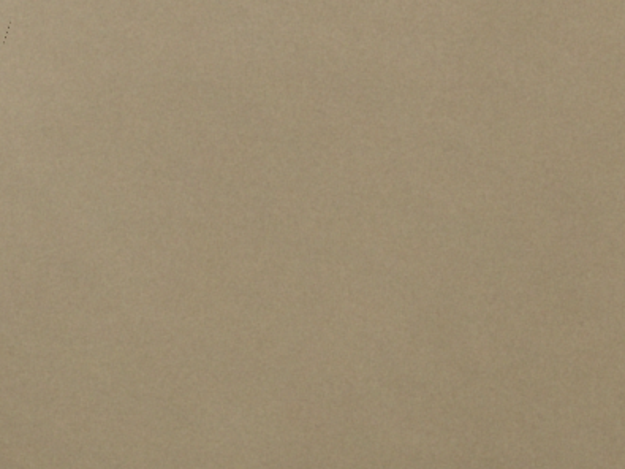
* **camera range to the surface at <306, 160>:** 83 mm
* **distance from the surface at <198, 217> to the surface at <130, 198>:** 4 mm
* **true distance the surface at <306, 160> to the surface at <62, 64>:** 15 mm
